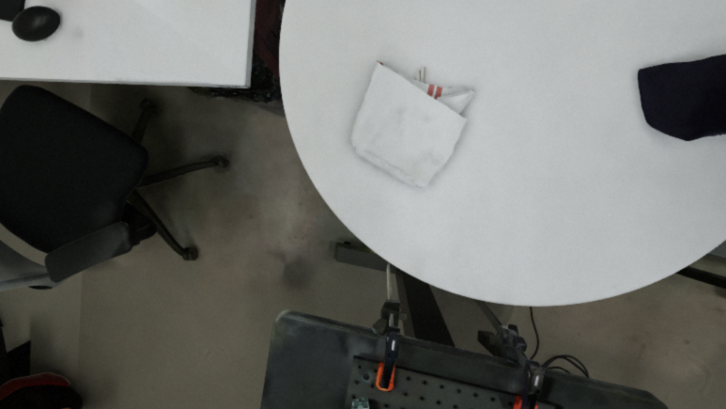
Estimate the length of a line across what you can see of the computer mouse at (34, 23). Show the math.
True span ≈ 9.5 cm
Opposite edges: (15, 33), (58, 12)
Span in the image = √((58 − 15)² + (33 − 12)²) = 48 px
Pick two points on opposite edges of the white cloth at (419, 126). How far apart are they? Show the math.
True span ≈ 17.7 cm
Opposite edges: (362, 101), (455, 142)
Span in the image = √((455 − 362)² + (142 − 101)²) = 102 px
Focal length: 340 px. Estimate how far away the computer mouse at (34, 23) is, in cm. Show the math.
Depth = focal length × true span / span in the image = 340 × 9.5 / 48 = 67.3 cm
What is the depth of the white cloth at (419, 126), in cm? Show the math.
Depth = focal length × true span / span in the image = 340 × 17.7 / 102 = 59.0 cm
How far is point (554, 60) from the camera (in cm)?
58.4
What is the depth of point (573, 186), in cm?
58.8
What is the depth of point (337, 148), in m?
0.634
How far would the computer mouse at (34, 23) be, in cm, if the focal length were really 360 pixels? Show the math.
Depth = focal length × true span / span in the image = 360 × 9.5 / 48 = 71.2 cm
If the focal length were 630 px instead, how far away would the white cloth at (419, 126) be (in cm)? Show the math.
Depth = focal length × true span / span in the image = 630 × 17.7 / 102 = 109.3 cm
